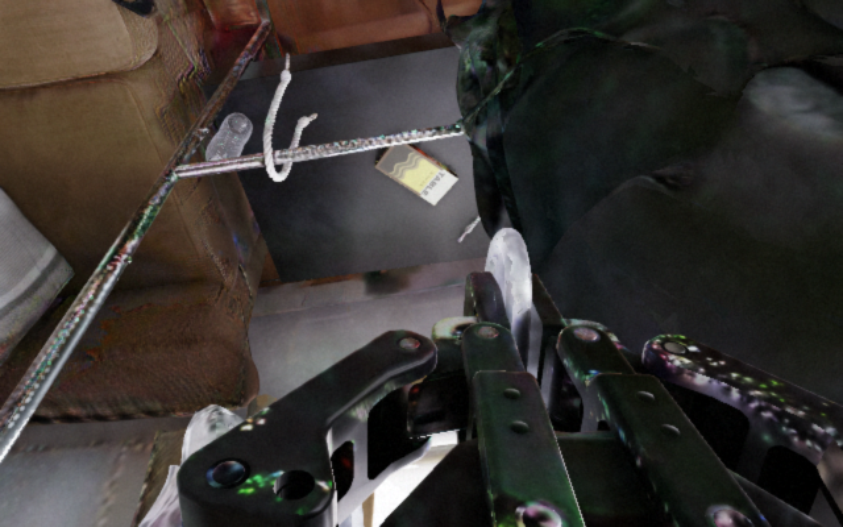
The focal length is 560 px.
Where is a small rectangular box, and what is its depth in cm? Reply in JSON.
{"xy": [411, 170], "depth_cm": 129.8}
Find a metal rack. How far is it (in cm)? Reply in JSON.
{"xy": [21, 401], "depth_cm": 51.7}
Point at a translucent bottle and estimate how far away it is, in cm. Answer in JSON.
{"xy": [232, 137], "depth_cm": 113.6}
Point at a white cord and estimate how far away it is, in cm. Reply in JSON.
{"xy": [268, 144], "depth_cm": 81.7}
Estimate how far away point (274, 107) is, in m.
0.877
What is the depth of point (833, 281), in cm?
32.6
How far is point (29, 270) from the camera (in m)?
1.377
